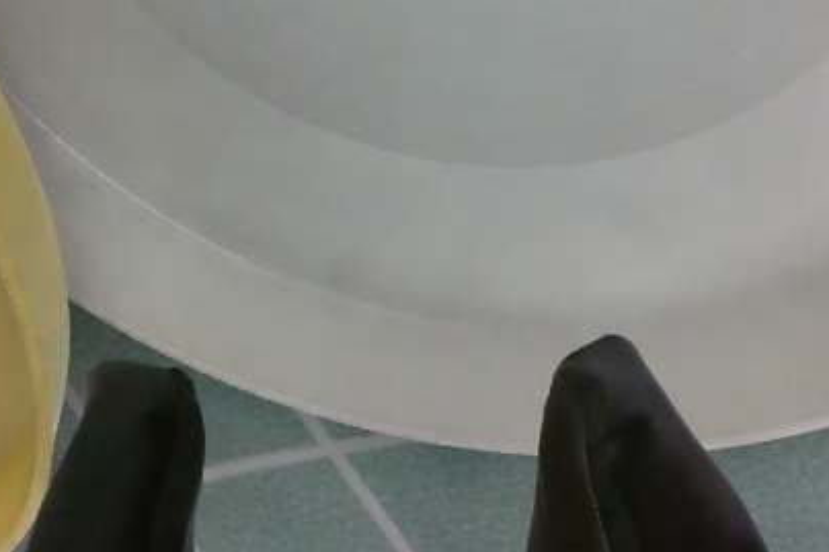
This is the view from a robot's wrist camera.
Sideways move to line up with the spot at pixel 156,154, please. (in centimeters) No need to be exact.
=> 2 cm left
How much farther forward along the gripper's axis is the spot at pixel 156,154 than the fingertips, in centimeters? No need to be exact.
=> 11 cm
